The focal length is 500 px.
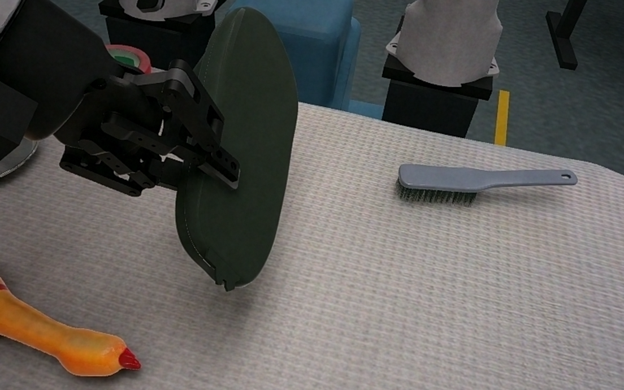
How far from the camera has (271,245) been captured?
15.83 inches

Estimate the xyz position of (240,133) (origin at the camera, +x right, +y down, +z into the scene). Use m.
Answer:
(-0.057, -0.049, 0.402)

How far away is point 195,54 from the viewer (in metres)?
0.92

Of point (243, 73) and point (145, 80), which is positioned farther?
point (243, 73)

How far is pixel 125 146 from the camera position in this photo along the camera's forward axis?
0.33 m

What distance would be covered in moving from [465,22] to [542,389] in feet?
1.65

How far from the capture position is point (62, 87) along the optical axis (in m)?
0.27

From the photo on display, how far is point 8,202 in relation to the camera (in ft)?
1.79

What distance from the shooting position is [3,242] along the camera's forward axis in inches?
19.95

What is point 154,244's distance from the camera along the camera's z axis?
0.52 m

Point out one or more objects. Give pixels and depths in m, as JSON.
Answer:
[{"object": "yellow rubber chicken", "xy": [101, 348], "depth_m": 0.397}, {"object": "grey brush", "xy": [465, 179], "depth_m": 0.594}]

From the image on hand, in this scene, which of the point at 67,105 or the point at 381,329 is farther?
the point at 381,329

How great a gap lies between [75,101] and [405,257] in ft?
1.22

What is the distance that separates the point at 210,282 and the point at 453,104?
497 millimetres

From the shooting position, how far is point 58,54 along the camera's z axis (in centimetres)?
26.5

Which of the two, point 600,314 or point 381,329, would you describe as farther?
point 600,314

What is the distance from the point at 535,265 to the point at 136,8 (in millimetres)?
724

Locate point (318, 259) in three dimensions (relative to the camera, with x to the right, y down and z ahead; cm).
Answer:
(0.7, 6.8, 52.8)
